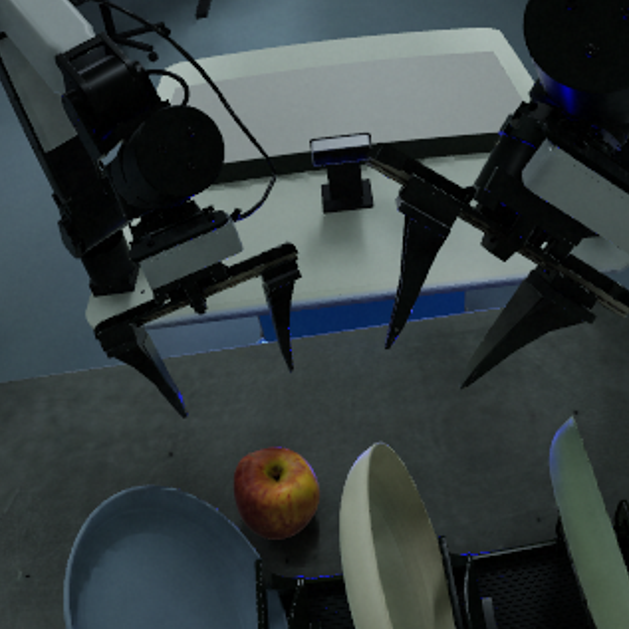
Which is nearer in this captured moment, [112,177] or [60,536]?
[112,177]

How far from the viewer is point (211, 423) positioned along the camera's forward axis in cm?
63.8

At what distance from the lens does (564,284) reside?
0.330 m

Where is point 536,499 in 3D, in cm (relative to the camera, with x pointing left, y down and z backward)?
(-18.8, 15.9, -52.9)

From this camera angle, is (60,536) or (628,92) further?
(60,536)

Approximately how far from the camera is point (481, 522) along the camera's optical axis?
0.523 m

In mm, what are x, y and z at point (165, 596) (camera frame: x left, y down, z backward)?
(108, 195, -427)

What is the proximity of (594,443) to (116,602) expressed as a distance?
425 millimetres

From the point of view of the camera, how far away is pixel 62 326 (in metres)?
1.905

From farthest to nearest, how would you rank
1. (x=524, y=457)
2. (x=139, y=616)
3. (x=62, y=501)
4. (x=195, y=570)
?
(x=62, y=501), (x=524, y=457), (x=195, y=570), (x=139, y=616)

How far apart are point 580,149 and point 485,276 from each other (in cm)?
49.0

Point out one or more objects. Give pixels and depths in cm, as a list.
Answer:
- blue plate [157, 582]: 42.9 cm
- green plate [610, 620]: 30.1 cm
- cream plate [415, 600]: 45.1 cm

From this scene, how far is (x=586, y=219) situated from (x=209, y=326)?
161.0cm

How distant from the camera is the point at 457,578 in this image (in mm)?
482

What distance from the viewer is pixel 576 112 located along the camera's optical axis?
28.4 cm

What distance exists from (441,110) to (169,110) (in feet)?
2.003

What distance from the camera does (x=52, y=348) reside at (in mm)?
1845

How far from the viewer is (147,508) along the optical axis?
452 mm
